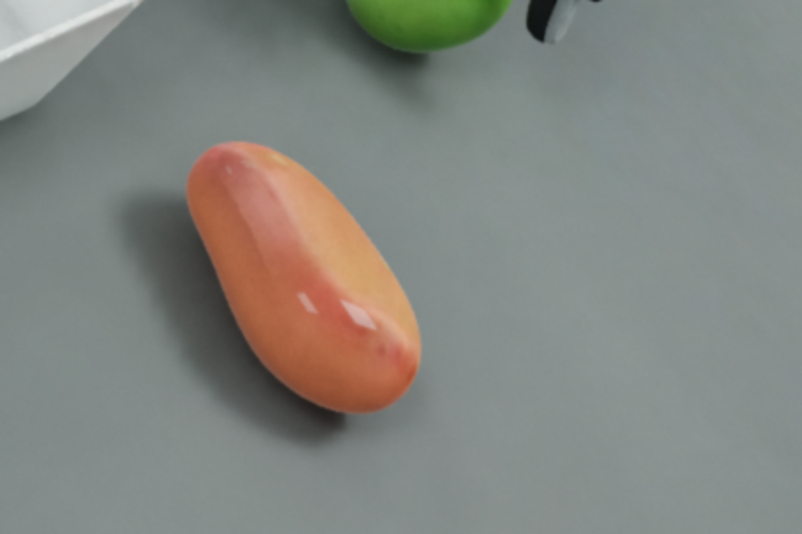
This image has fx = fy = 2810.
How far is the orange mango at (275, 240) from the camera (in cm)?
113.1
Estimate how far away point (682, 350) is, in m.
1.32
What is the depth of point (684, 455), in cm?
127.1
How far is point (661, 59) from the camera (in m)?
1.47
